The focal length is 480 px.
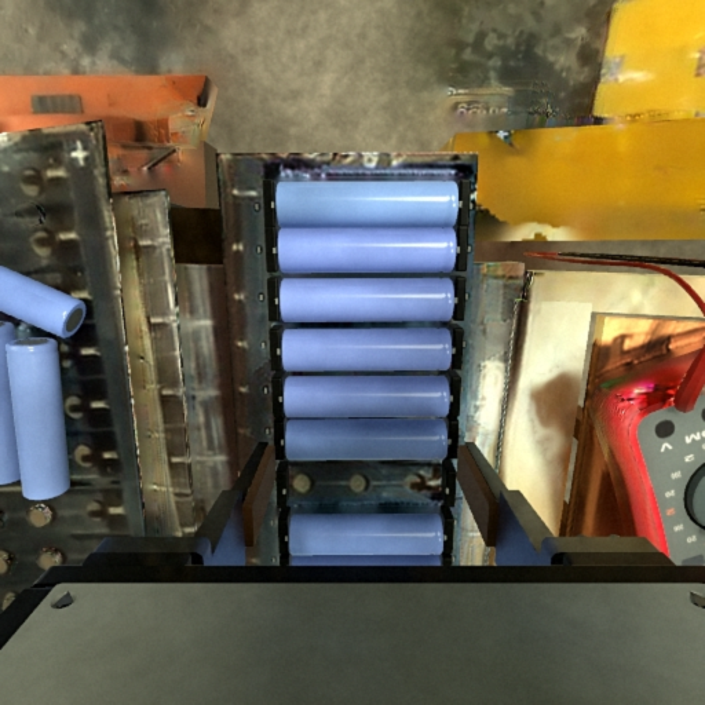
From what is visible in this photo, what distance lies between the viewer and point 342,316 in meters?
0.190

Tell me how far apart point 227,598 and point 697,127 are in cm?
60.6

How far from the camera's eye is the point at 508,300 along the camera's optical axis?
0.230m

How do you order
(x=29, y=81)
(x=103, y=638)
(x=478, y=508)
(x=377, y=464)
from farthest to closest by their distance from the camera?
(x=29, y=81)
(x=377, y=464)
(x=478, y=508)
(x=103, y=638)

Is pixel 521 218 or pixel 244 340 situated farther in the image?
pixel 521 218

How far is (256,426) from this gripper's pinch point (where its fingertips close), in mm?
54

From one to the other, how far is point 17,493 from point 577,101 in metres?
0.783

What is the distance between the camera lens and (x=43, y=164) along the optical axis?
0.652 feet

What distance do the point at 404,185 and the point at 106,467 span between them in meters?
0.186

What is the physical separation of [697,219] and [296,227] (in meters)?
0.514

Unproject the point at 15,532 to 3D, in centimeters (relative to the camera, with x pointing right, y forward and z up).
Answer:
(-16.5, 23.8, -8.8)

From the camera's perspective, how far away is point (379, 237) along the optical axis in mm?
183

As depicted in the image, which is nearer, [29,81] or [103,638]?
[103,638]

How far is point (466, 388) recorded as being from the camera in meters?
0.214

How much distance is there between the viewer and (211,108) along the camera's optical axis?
65.9 centimetres

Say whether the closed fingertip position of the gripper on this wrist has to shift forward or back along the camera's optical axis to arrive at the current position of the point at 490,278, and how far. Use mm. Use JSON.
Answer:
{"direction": "forward", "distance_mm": 29}

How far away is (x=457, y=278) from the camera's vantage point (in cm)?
19.1

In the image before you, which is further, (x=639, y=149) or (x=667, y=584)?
(x=639, y=149)

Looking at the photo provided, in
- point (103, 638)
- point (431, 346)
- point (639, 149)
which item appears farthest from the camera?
point (639, 149)

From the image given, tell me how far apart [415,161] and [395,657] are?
170 mm

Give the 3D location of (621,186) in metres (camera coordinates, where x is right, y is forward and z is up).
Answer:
(0.282, 0.507, 0.174)

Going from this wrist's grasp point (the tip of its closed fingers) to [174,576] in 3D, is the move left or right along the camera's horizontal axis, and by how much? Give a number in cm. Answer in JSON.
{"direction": "left", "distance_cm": 4.2}

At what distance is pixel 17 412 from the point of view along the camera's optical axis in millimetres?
205

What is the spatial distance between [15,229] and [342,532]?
0.623 feet

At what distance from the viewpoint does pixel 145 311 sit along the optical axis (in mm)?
233

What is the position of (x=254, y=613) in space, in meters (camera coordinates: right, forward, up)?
(-0.018, 0.089, -0.048)

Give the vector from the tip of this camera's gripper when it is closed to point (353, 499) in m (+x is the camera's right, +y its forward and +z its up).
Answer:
(-0.005, 0.028, -0.024)
